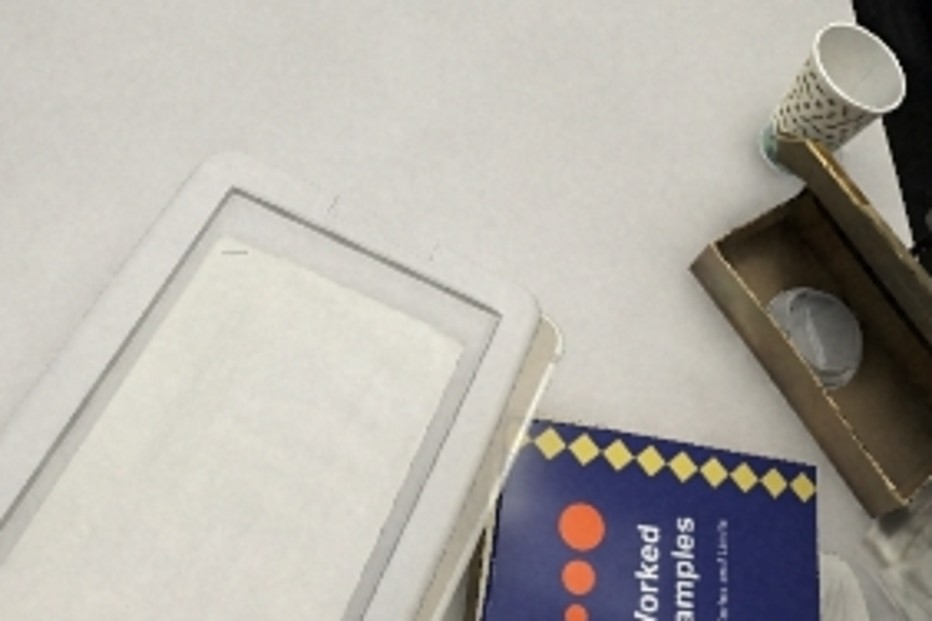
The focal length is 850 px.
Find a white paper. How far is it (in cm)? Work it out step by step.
Position in the image: (236, 421)
Edge pixels: (92, 427), (369, 551)
Size in the image = √((369 − 92)² + (551 − 427)²) = 303 px
Physical size ≈ 13.9 cm
Depth = focal length × physical size ÷ size in the image = 850 × 13.9 ÷ 303 = 39.0 cm
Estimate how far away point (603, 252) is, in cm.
68.1
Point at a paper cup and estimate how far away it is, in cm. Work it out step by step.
Position in the image: (817, 110)
Edge pixels: (796, 73), (858, 135)
Size in the image = √((858 − 796)² + (135 − 73)²) = 88 px
Physical size ≈ 7.3 cm
Depth = focal length × physical size ÷ size in the image = 850 × 7.3 ÷ 88 = 70.5 cm
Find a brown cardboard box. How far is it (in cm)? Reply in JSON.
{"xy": [907, 378], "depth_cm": 73.6}
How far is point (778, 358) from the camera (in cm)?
67.3
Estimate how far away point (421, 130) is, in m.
0.664
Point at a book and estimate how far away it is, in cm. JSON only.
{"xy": [570, 569], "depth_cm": 52.9}
